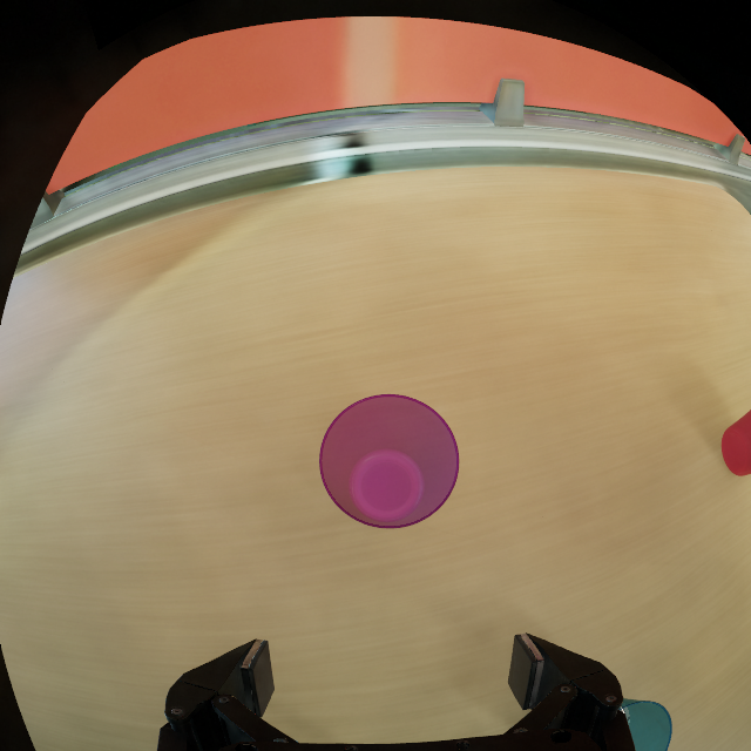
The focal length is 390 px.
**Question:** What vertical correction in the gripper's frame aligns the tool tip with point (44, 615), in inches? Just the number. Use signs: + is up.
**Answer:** -3.5

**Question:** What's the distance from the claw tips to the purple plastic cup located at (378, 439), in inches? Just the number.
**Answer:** 5.9

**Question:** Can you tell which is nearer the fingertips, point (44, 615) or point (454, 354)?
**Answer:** point (454, 354)

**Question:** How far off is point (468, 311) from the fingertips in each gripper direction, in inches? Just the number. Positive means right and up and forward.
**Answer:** (3.2, 8.2, 7.3)

